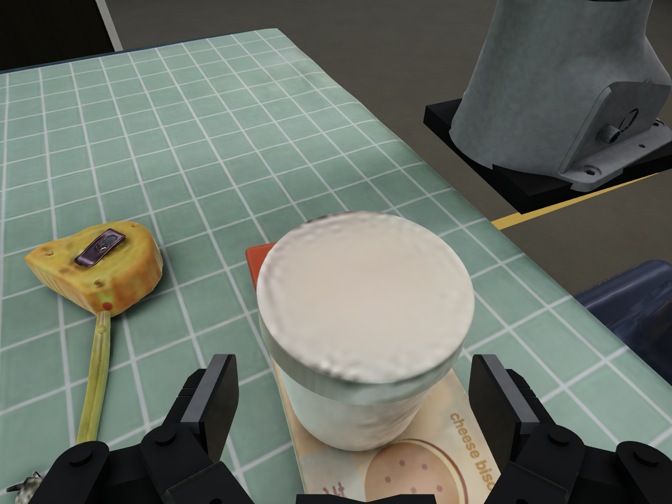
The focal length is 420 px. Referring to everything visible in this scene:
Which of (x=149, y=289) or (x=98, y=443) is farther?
(x=149, y=289)

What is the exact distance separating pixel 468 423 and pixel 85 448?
0.519 ft

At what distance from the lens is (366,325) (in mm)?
137

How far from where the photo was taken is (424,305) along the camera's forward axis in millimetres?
143

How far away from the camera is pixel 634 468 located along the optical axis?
99 mm

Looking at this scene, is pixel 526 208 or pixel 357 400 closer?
pixel 357 400

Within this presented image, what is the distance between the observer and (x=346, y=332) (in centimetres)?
13.5

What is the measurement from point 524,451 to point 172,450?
8.7cm

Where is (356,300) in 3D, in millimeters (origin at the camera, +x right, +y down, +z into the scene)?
(7, 16, 144)

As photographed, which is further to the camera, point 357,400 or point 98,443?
point 357,400

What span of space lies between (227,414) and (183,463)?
3.9cm

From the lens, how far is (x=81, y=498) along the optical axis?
3.58 inches

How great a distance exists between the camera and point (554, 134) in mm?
352

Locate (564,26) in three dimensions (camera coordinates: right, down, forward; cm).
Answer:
(16.7, -16.5, 30.6)

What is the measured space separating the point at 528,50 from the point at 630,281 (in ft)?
1.974

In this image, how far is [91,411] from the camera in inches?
9.52

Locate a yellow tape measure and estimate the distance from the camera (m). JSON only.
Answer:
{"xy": [100, 272], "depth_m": 0.274}

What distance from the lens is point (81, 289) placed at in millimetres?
265
